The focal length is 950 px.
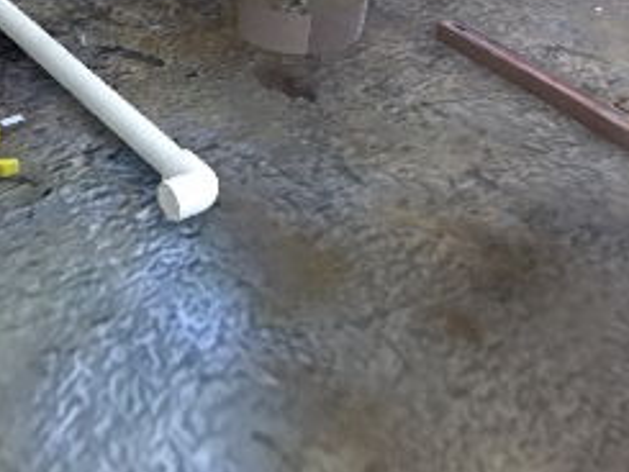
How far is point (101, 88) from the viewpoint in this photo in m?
0.91

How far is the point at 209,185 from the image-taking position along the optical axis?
0.82m

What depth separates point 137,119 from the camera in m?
0.87

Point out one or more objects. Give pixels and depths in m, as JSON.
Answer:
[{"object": "reddish bar", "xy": [620, 124], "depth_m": 1.010}, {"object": "white pvc pipe", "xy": [186, 188], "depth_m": 0.805}]

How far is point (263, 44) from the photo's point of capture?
1.08 metres

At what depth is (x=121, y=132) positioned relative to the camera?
0.88m

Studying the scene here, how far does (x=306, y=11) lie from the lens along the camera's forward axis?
1.05 meters

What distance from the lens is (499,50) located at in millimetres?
1102

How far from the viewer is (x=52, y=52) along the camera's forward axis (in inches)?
37.17
